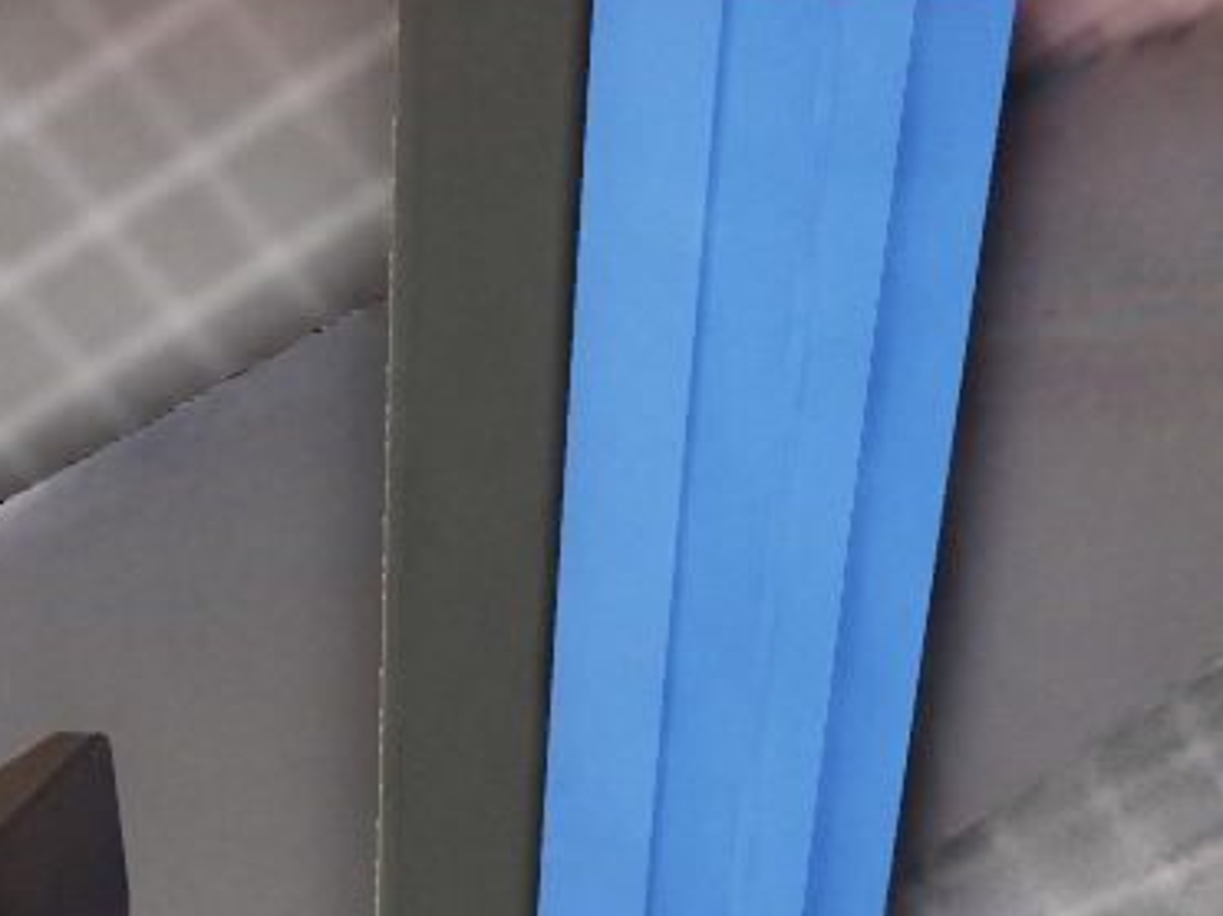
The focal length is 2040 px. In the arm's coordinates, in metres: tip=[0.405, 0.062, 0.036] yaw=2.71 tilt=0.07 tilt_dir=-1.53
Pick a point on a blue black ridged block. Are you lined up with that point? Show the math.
Blue black ridged block: at (565, 449)
Going straight down, the gripper lands at: (760, 468)
Gap right in the picture ≈ -0.014 m
Gap up in the picture ≈ 0.000 m
Picture right, in the arm's axes = (cos(yaw), sin(yaw)) = (cos(2.71), sin(2.71)) = (-0.908, 0.418)
Picture up, in the arm's axes = (-sin(yaw), cos(yaw)) = (-0.418, -0.908)
Move = gap right × picture right + gap up × picture up = -0.014 × (-0.908, 0.418) + 0.000 × (-0.418, -0.908) = (0.013, -0.006) m
Target = tip + move = (0.405, 0.062) + (0.013, -0.006) = (0.418, 0.056) m
Distance to move = √(0.013² + (-0.006)²) = 0.014 m
Lined up (within 0.02 m)? 0.014 < 0.02, so yes
